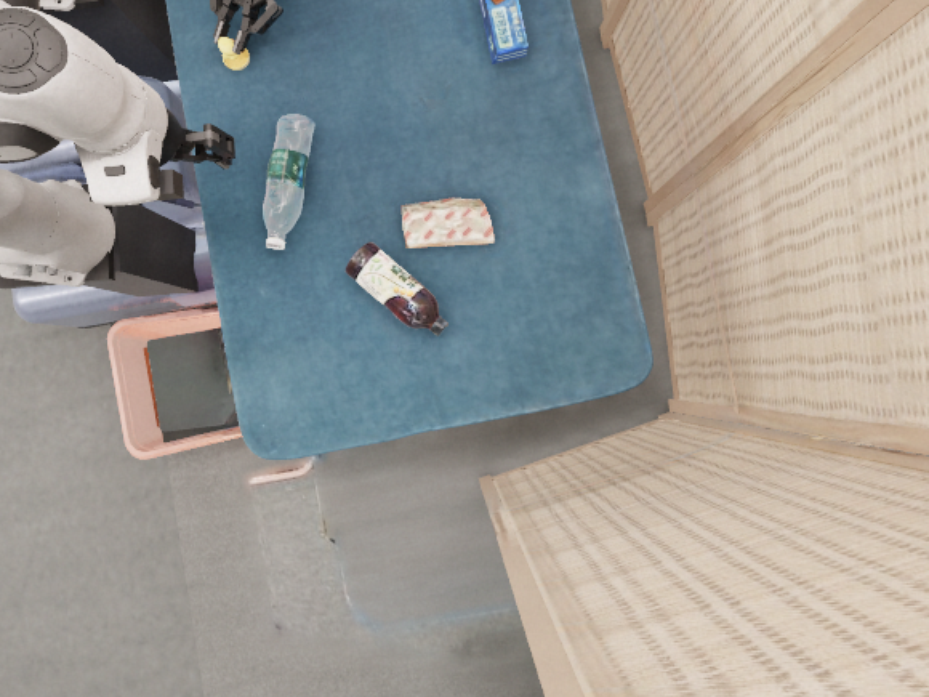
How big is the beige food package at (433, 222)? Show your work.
Actual span ≈ 14.7 cm
Endpoints: (402, 224), (489, 220)
Apparent span = sqrt((489 - 402)^2 + (224 - 220)^2) = 87 px
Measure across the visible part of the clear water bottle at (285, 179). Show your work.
Actual span ≈ 20.9 cm
Endpoints: (276, 238), (296, 114)
Apparent span = sqrt((296 - 276)^2 + (238 - 114)^2) = 126 px
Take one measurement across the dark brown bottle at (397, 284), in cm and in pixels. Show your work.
Actual span ≈ 6.5 cm
Endpoints: (382, 302), (408, 272)
Apparent span = sqrt((408 - 382)^2 + (302 - 272)^2) = 40 px
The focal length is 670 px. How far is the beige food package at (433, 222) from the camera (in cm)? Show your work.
Distance from the camera = focal length * actual span / apparent span = 670 * 14.7 / 87 = 113.2 cm
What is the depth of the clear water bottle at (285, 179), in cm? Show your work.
Distance from the camera = focal length * actual span / apparent span = 670 * 20.9 / 126 = 111.1 cm
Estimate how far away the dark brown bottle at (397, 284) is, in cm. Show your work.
Distance from the camera = focal length * actual span / apparent span = 670 * 6.5 / 40 = 108.9 cm
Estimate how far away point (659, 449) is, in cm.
142.4
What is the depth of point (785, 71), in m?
1.051
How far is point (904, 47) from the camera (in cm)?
79.1
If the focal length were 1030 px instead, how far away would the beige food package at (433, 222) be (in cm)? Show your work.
Distance from the camera = focal length * actual span / apparent span = 1030 * 14.7 / 87 = 174.0 cm
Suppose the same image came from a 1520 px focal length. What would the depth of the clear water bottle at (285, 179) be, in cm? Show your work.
Distance from the camera = focal length * actual span / apparent span = 1520 * 20.9 / 126 = 252.1 cm
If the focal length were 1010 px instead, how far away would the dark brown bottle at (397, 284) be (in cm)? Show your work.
Distance from the camera = focal length * actual span / apparent span = 1010 * 6.5 / 40 = 164.1 cm
